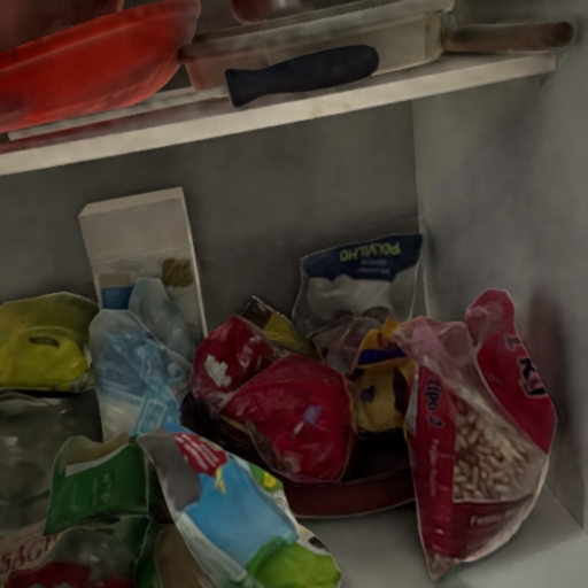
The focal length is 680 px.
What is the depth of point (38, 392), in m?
0.704
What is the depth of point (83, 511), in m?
0.547
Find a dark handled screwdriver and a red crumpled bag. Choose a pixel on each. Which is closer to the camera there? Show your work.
Dark handled screwdriver: pixel (326, 63), depth: about 45.0 cm
Red crumpled bag: pixel (298, 443), depth: about 60.6 cm
Compare the depths: 45.0 < 60.6
Closer to the camera: dark handled screwdriver
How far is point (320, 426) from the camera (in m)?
0.620
